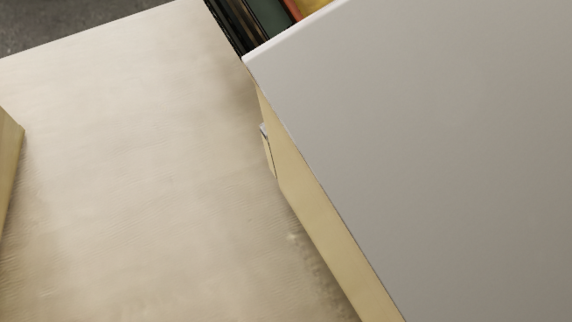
Checking: how far is the spot at pixel (439, 234) from the spot at pixel (278, 230) in cm? -> about 70 cm
quick check: the spot at pixel (439, 234) or the spot at pixel (136, 301) closer to cam? -> the spot at pixel (439, 234)
Report the depth difference of the spot at pixel (278, 230) with respect to the spot at pixel (283, 5). Use cm. -> about 36 cm
camera to the spot at pixel (62, 83) distance pls
Use cm. -> about 226 cm
In this image, is the spot at pixel (235, 286) over 100 cm away from the camera? -> yes
Depth to the spot at pixel (169, 49), please. Use cm. -> about 227 cm
